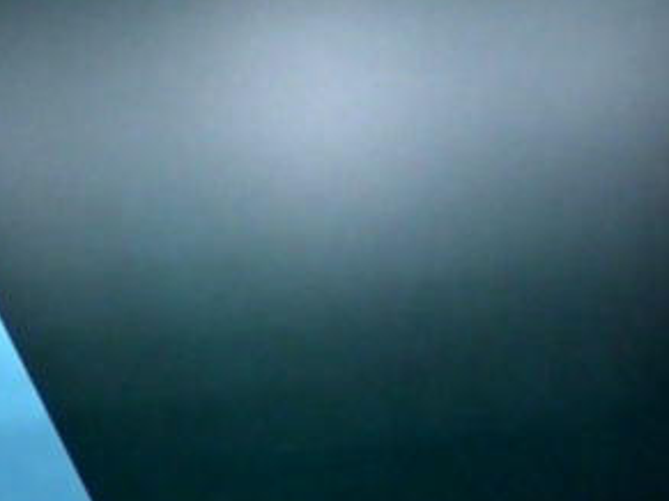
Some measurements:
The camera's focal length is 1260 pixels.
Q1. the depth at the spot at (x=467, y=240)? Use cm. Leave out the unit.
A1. 15.0

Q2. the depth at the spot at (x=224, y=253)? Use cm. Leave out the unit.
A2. 15.1

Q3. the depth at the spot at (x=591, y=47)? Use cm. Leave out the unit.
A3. 14.7

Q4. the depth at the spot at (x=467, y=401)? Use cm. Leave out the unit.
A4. 15.3

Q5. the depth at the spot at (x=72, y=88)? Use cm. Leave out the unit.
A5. 14.9

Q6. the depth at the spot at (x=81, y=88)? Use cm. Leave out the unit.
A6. 14.9

